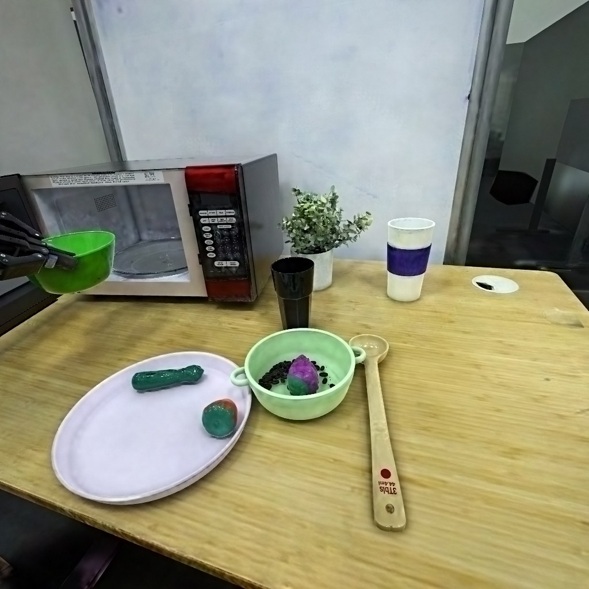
**Depth of the black cup at (298, 295) from the viewer? Tell me briefly.**
The distance between the lens and the black cup at (298, 295) is 573 mm.

**Depth of the potted plant at (323, 252) from the viewer? Tell me briefly.**
The distance between the lens and the potted plant at (323, 252) is 734 mm.

**Depth of the point at (41, 257) from the viewer? Tell me briefly.**
The distance between the lens and the point at (41, 257) is 456 mm.

**Depth of the purple grapes at (302, 381) from the viewer? Tell me briefly.**
The distance between the lens and the purple grapes at (302, 381) is 450 mm.

**Depth of the light green pot at (285, 343) from the viewer? Tell me briefly.**
The distance between the lens and the light green pot at (285, 343) is 541 mm.

